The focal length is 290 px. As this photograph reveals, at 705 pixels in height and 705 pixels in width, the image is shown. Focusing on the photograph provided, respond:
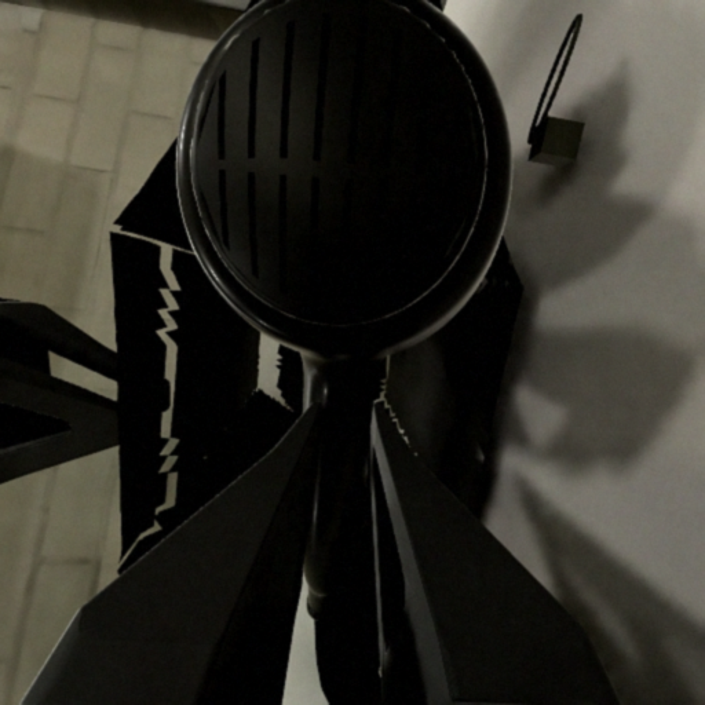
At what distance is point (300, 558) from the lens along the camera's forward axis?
0.271 feet

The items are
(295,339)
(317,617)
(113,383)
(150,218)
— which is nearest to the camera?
(295,339)

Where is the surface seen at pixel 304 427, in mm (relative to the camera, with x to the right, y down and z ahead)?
(-14, 22, 85)

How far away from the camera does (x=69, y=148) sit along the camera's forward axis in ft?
1.425

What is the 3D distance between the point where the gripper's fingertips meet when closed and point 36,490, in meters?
0.503

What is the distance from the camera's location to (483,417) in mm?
125

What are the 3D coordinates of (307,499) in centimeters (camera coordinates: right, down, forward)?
(-1.4, 4.5, 9.0)

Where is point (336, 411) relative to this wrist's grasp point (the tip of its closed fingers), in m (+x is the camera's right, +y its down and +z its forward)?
(-0.004, -0.001, 0.001)

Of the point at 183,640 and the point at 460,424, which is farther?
the point at 460,424

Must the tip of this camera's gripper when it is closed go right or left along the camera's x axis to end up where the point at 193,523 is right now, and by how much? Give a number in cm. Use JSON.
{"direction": "left", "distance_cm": 2.4}

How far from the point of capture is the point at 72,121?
1.448 ft

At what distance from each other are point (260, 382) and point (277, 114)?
41.1 cm

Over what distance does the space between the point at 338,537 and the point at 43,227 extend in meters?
0.581

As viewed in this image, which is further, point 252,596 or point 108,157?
point 108,157

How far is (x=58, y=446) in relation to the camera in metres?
0.101

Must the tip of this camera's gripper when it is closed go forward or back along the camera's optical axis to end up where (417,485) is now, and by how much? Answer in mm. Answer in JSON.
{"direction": "back", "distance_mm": 48}

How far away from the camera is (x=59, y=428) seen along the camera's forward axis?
5.32 inches

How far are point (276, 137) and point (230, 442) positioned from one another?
0.698 feet

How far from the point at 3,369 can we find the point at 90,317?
1.351 feet

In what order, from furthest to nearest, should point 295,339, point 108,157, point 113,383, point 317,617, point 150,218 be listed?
point 108,157
point 113,383
point 317,617
point 150,218
point 295,339

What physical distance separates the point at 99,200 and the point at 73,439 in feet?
1.633

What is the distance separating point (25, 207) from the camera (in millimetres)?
419

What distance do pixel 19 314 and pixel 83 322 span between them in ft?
1.211

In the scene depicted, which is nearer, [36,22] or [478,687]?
[478,687]

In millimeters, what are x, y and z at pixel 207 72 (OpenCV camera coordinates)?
(-25, -47, 50)

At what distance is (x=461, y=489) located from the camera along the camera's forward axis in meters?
0.140

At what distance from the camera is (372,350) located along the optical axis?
6.3 cm
